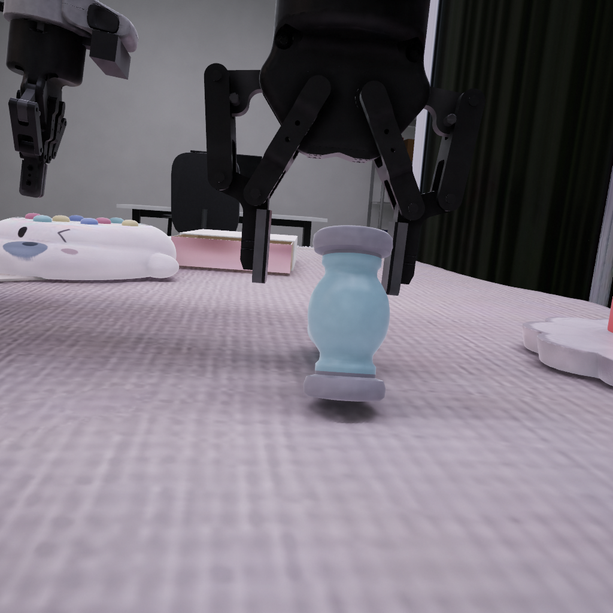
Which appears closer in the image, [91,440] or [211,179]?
[91,440]

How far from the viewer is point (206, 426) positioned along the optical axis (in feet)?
0.701

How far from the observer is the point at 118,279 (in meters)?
0.583

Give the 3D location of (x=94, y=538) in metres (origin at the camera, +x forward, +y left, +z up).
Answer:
(0.139, 0.050, -0.055)

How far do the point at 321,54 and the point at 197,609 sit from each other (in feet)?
0.808

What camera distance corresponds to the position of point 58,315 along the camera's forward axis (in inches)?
15.44

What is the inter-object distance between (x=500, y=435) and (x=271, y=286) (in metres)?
0.412

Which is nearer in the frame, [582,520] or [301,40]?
[582,520]

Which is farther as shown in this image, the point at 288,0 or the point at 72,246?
the point at 72,246

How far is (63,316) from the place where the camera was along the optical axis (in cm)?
39.0

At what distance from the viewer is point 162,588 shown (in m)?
0.122

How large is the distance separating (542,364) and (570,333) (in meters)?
0.036

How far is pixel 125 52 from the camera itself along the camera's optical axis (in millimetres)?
637

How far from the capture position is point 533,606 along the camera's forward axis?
0.411ft

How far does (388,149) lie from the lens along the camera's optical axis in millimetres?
282

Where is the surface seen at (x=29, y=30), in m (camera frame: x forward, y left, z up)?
(0.581, 0.275, 0.274)

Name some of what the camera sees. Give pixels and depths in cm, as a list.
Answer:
- white flower-shaped plate [563, 341]: 34.1 cm
- light blue hammer [363, 306]: 22.9 cm

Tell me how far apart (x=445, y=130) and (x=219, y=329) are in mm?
187
